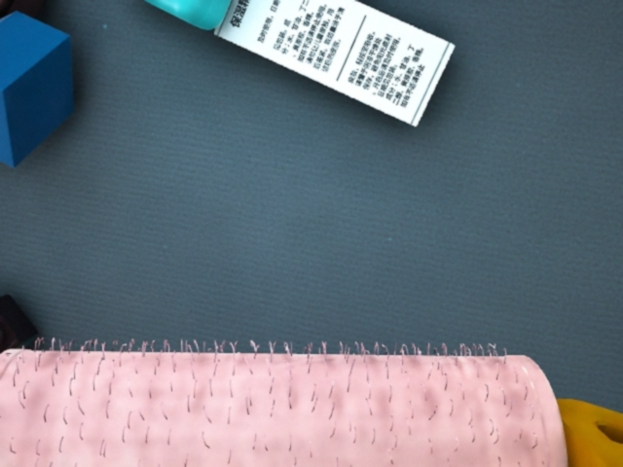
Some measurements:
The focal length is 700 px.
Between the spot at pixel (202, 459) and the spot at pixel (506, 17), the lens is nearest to the spot at pixel (202, 459).
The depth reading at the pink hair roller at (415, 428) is 8.2cm.
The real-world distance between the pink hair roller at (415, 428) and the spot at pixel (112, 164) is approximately 18.8cm.
